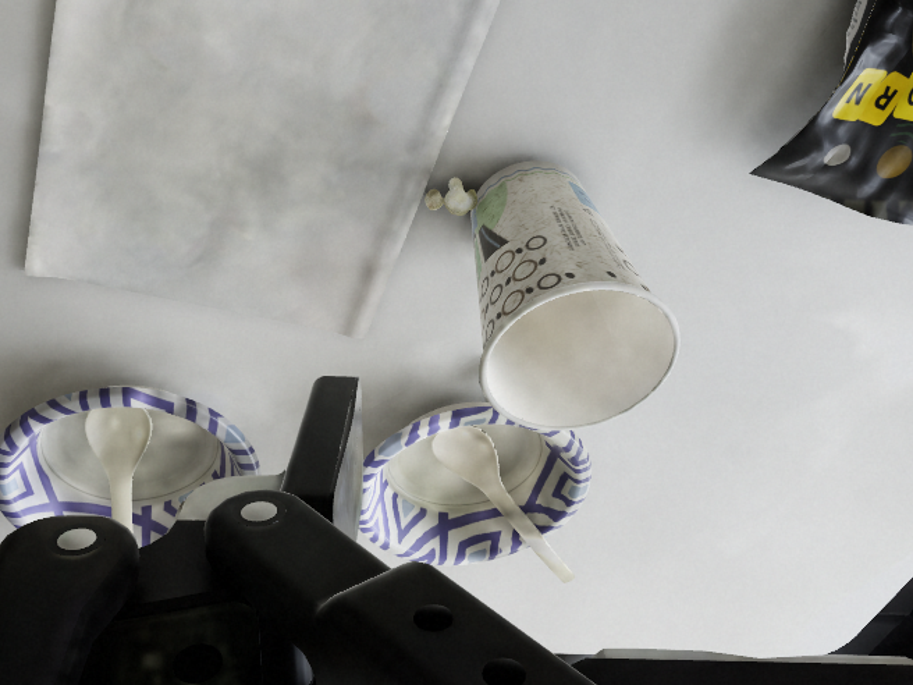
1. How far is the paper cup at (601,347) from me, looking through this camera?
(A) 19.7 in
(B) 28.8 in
(A) 19.7 in
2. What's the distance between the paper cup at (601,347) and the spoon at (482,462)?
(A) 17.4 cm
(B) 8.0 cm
(A) 17.4 cm
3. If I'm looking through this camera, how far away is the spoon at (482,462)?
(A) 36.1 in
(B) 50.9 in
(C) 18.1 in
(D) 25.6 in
(D) 25.6 in
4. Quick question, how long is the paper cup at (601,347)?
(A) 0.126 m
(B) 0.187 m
(A) 0.126 m
